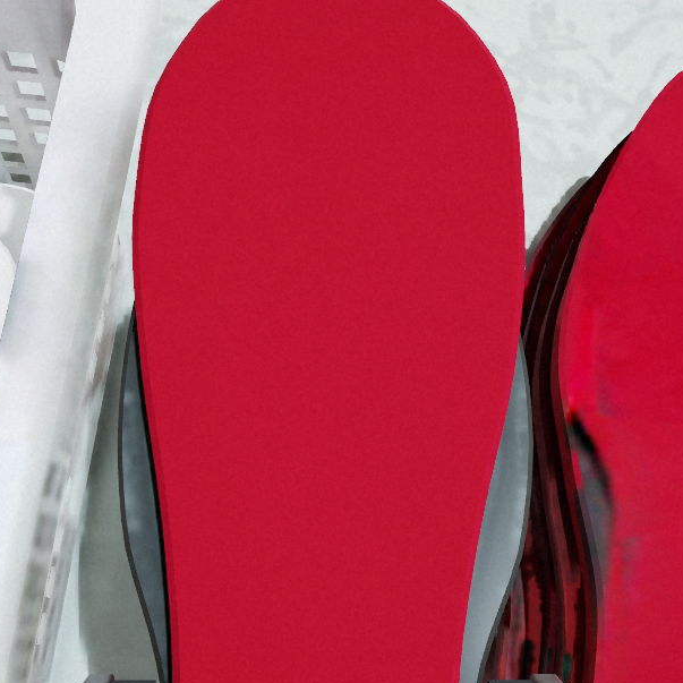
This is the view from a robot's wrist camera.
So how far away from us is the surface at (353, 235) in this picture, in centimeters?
About 19.7 cm.
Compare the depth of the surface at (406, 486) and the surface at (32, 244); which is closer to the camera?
The surface at (406, 486).
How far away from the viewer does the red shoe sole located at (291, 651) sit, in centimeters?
About 17.0 cm.
